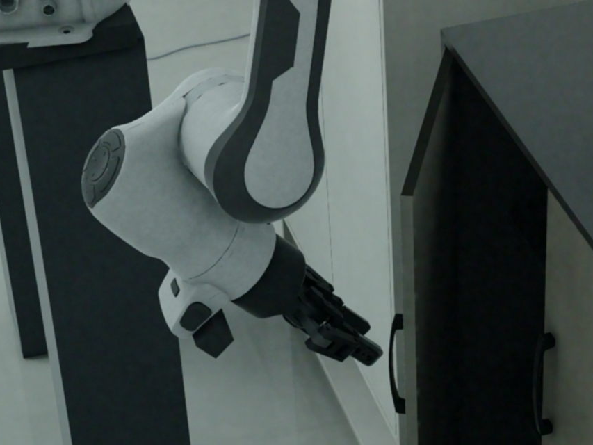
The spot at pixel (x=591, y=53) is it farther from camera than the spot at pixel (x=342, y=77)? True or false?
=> false
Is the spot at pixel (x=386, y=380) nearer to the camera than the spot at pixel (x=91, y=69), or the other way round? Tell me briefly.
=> The spot at pixel (x=91, y=69) is the nearer one.
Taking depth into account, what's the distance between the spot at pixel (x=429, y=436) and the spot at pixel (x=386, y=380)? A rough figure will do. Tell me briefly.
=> Estimated: 52 cm.
